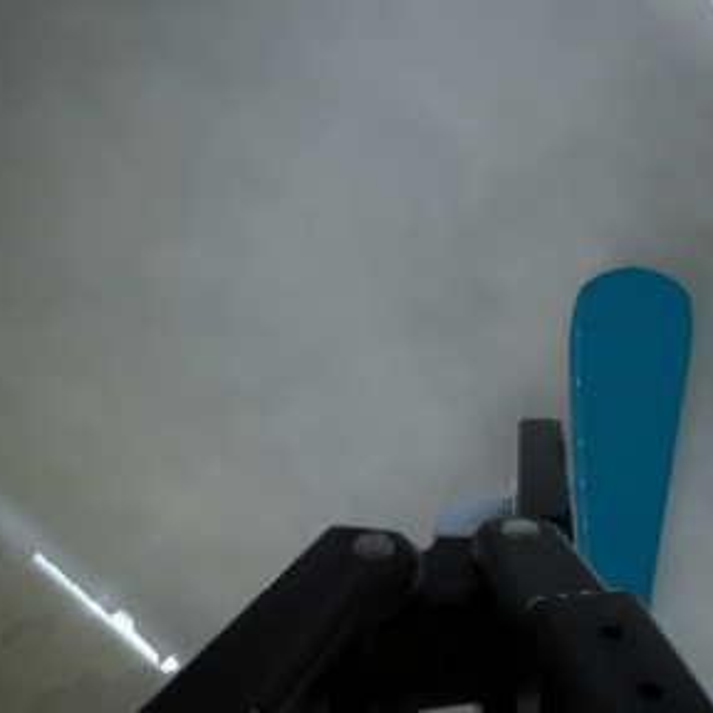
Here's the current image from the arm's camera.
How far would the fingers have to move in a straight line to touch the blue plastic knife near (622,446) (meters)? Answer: Roughly 0.021 m.
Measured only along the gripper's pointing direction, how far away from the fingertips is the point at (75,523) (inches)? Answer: 0.8 in more.
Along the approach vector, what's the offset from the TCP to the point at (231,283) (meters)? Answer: Close to 0.028 m.
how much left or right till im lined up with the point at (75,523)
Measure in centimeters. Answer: It's 11.6 cm to the left.
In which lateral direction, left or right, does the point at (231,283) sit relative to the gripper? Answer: From what I can see, left.
